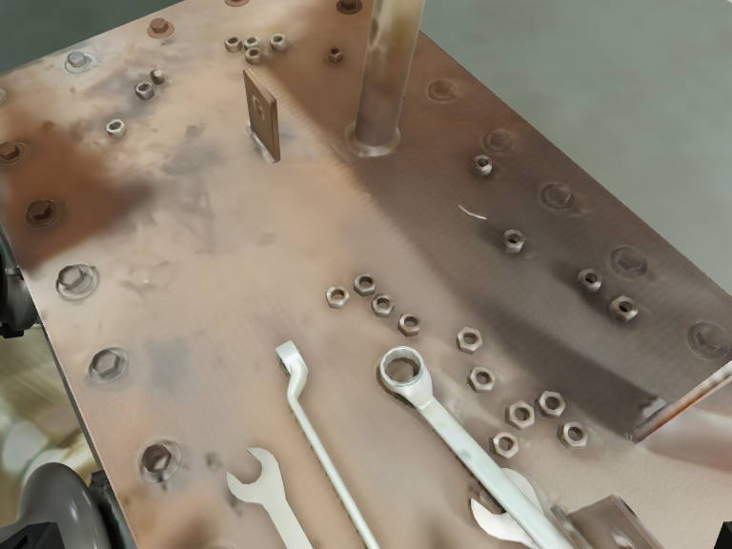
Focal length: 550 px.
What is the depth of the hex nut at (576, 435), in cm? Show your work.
Actual size ≈ 1.6 cm
Edges: (558, 435), (588, 435)
Apparent size = 588 - 558 = 30 px
Distance = focal length · actual size / apparent size = 550 · 1.6 / 30 = 29.3 cm
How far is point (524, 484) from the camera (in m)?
0.301
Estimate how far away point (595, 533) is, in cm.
27.3
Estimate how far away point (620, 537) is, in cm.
25.8
